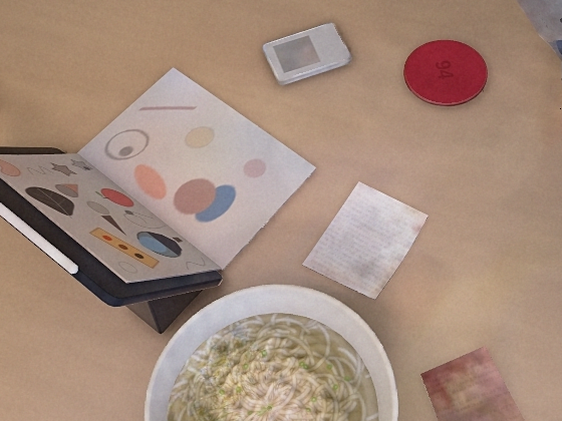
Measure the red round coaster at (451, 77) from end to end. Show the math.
Physical size ≈ 9.2 cm
Opposite edges: (403, 73), (487, 73)
Size in the image = 487 − 403 = 84 px
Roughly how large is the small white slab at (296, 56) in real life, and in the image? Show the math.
Physical size ≈ 9.0 cm
Opposite edges: (270, 66), (344, 41)
Size in the image = √((344 − 270)² + (66 − 41)²) = 78 px
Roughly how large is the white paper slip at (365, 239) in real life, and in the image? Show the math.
Physical size ≈ 8.2 cm
Opposite edges: (332, 221), (402, 261)
Size in the image = √((402 − 332)² + (261 − 221)²) = 81 px
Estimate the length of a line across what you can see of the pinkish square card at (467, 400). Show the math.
Physical size ≈ 6.9 cm
Opposite edges: (435, 414), (505, 384)
Size in the image = √((505 − 435)² + (414 − 384)²) = 76 px
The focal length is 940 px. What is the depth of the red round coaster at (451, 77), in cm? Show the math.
Distance = focal length × physical size ÷ size in the image = 940 × 9.2 ÷ 84 = 103.0 cm
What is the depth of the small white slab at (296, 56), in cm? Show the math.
Distance = focal length × physical size ÷ size in the image = 940 × 9.0 ÷ 78 = 108.5 cm
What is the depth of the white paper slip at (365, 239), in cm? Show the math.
Distance = focal length × physical size ÷ size in the image = 940 × 8.2 ÷ 81 = 95.2 cm
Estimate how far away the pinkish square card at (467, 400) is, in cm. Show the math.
Distance = focal length × physical size ÷ size in the image = 940 × 6.9 ÷ 76 = 85.3 cm
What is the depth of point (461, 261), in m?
0.921
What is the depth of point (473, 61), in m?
1.055
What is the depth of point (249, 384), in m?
0.789
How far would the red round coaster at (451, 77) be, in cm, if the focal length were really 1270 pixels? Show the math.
Distance = focal length × physical size ÷ size in the image = 1270 × 9.2 ÷ 84 = 139.1 cm
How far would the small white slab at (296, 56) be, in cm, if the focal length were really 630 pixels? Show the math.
Distance = focal length × physical size ÷ size in the image = 630 × 9.0 ÷ 78 = 72.7 cm
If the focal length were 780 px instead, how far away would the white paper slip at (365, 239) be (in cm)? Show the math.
Distance = focal length × physical size ÷ size in the image = 780 × 8.2 ÷ 81 = 79.0 cm
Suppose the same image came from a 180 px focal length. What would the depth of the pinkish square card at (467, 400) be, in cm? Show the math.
Distance = focal length × physical size ÷ size in the image = 180 × 6.9 ÷ 76 = 16.3 cm
